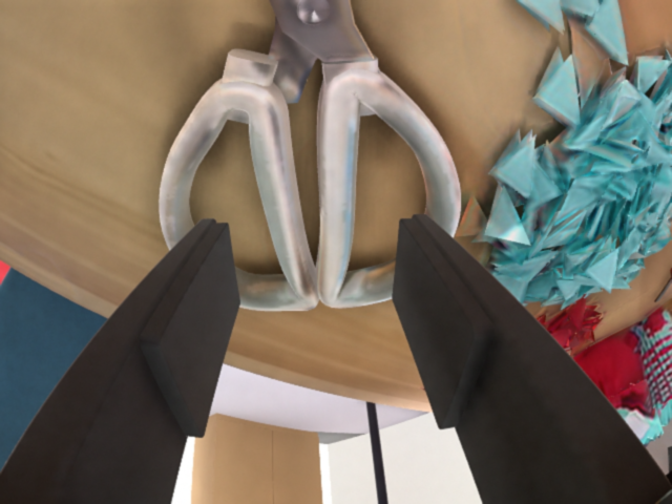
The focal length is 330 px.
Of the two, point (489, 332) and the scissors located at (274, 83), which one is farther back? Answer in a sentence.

Looking at point (489, 332) and the scissors located at (274, 83), the one further back is the scissors located at (274, 83).

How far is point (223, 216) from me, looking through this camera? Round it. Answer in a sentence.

The distance between the lens and point (223, 216) is 10 cm.

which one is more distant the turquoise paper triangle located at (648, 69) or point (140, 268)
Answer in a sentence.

Between the turquoise paper triangle located at (648, 69) and point (140, 268), the greater distance from the camera belongs to point (140, 268).

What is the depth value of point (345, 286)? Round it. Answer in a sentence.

Looking through the camera, point (345, 286) is about 12 cm away.

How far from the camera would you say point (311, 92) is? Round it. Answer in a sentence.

Relative to the camera, point (311, 92) sits at a depth of 8 cm.

